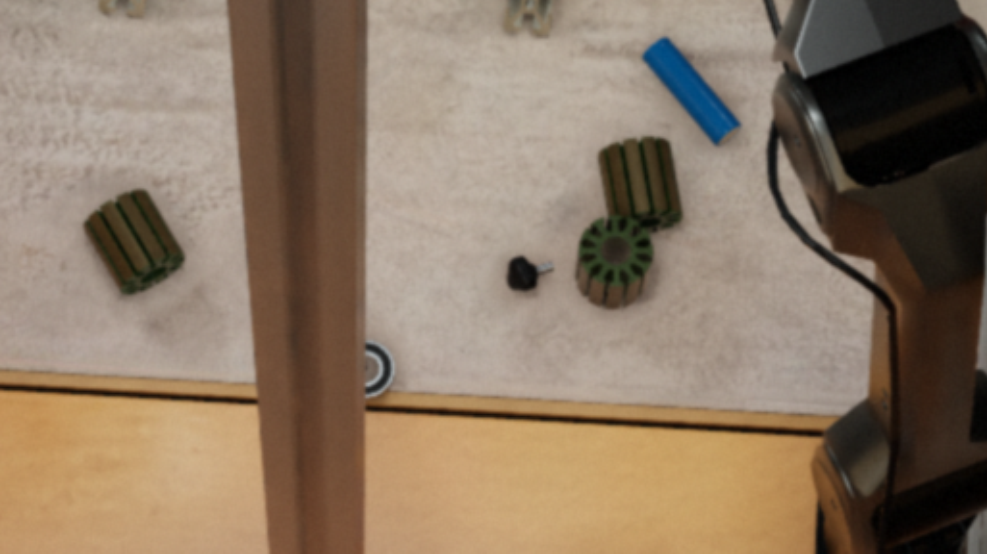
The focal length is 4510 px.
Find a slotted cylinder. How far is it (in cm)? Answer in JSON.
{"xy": [632, 262], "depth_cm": 239.9}
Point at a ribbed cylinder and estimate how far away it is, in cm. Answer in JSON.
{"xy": [137, 251], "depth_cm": 240.3}
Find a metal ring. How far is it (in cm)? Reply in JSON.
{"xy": [385, 374], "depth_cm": 241.4}
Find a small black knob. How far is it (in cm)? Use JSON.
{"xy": [518, 277], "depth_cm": 242.3}
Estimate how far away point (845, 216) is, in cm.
205.6
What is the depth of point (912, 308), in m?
2.095
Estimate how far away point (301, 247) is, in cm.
161.9
